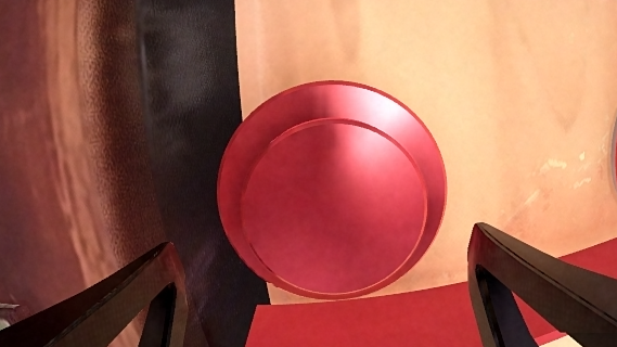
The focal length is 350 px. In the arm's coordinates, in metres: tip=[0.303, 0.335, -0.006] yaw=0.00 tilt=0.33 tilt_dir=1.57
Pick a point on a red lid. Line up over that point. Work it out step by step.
Red lid: at (288, 214)
Where the gripper would land: (320, 225)
Gap right in the picture ~ -0.011 m
Gap up in the picture ~ 0.005 m
Picture right, in the arm's axes = (cos(yaw), sin(yaw)) = (cos(0.00), sin(0.00)) = (1.000, 0.000)
Picture up, in the arm's axes = (-sin(yaw), cos(yaw)) = (0.000, 1.000)
Move = gap right * picture right + gap up * picture up = -0.011 * (1.000, 0.000) + 0.005 * (0.000, 1.000) = (-0.011, 0.005) m
Target = tip + move = (0.303, 0.335) + (-0.011, 0.005) = (0.292, 0.340) m
Length of the move = sqrt((-0.011)**2 + 0.005**2) = 0.012 m
Already lined up (within 0.02 m)? 0.012 < 0.02, so yes
